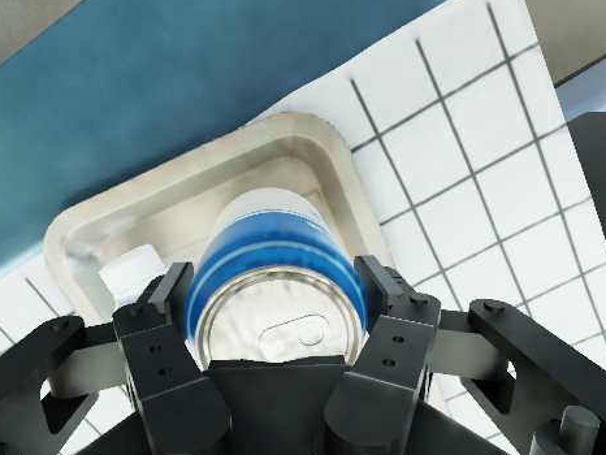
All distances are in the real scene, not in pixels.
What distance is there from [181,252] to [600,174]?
0.51 m

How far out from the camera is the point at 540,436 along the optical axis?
74mm

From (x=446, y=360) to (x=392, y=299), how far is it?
22 mm

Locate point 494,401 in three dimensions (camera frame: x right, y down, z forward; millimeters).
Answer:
(48, 44, 100)

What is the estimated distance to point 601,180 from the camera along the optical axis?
0.50 meters

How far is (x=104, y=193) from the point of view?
7.99 inches

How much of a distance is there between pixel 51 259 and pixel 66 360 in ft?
0.47

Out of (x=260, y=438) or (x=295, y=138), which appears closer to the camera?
(x=260, y=438)

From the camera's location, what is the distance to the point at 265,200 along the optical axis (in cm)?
17.4

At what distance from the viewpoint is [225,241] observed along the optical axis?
0.432 ft

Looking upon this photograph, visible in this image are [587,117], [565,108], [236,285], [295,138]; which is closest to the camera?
[236,285]

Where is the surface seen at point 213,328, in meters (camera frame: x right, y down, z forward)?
(-0.028, 0.031, 0.117)

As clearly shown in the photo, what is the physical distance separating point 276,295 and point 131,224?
14.0cm

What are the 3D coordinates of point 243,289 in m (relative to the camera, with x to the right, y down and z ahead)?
(-0.018, 0.019, 0.114)

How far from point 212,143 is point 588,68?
0.93 meters

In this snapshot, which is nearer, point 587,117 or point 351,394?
point 351,394

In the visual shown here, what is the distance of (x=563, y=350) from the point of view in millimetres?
89

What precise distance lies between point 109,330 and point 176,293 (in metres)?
0.02

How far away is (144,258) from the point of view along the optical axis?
19.2 cm

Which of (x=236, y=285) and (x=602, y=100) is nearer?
(x=236, y=285)

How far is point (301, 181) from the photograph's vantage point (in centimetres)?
22.1

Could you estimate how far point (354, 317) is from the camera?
120 mm

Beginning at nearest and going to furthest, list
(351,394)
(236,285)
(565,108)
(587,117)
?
(351,394) → (236,285) → (587,117) → (565,108)
